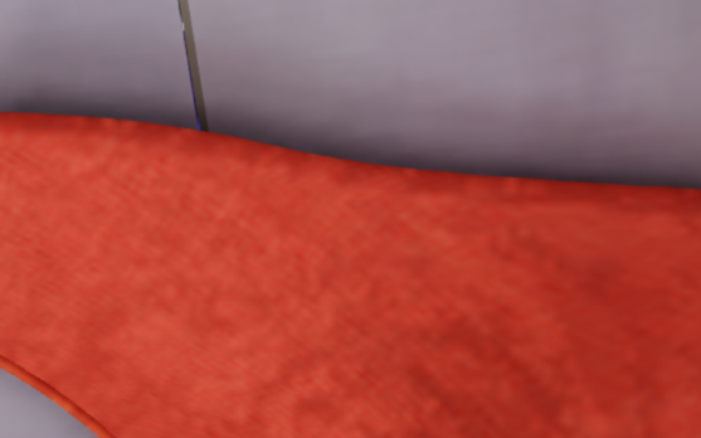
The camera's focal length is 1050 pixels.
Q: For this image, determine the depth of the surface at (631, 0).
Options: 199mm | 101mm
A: 199mm
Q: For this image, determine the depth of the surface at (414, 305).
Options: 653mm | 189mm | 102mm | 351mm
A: 189mm
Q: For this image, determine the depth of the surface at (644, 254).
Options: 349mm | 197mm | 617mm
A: 197mm
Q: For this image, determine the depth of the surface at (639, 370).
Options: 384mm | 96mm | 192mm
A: 192mm
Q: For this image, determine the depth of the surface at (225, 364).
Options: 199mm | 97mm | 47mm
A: 199mm
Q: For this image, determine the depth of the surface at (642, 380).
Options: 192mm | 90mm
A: 192mm
